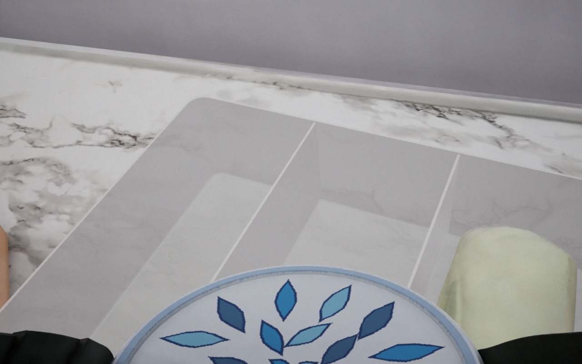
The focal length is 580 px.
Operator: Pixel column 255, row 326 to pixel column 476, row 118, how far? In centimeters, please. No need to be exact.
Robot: It's about 30 centimeters.
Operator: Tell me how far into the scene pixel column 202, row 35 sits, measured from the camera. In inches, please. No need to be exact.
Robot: Pixel column 202, row 35 sits about 17 inches away.
